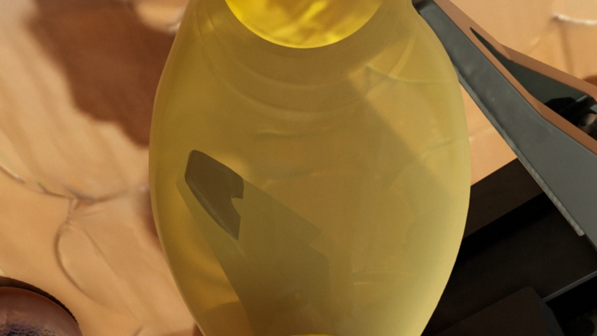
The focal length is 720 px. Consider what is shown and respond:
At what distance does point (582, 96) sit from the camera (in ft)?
0.62

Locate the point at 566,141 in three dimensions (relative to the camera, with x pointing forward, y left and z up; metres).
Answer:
(0.148, -0.055, 0.005)

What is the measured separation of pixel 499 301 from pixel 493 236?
0.094ft

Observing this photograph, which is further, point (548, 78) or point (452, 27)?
point (548, 78)

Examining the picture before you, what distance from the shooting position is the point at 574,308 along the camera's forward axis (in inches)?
7.49

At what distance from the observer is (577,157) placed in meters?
0.15

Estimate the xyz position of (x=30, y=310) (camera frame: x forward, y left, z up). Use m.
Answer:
(0.427, 0.160, -0.085)

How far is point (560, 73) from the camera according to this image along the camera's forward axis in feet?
0.62

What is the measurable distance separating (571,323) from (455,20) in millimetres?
83

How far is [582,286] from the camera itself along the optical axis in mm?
193

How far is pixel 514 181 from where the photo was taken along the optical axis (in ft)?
0.69

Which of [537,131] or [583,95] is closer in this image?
[537,131]

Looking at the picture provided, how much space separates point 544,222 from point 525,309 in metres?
0.03

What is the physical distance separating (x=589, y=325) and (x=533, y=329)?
0.02 m

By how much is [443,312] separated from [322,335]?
0.390 ft

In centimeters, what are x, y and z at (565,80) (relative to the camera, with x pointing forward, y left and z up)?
(18.6, -6.9, 2.3)

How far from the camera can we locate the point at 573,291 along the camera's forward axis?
194 mm

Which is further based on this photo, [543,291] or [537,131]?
[543,291]

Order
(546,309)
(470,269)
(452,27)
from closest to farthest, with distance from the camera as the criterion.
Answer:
(452,27) → (546,309) → (470,269)

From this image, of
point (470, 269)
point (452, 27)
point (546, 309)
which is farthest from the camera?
point (470, 269)

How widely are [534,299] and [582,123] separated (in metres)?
0.05

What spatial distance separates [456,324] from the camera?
187 millimetres

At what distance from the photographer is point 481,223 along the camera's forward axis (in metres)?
0.21
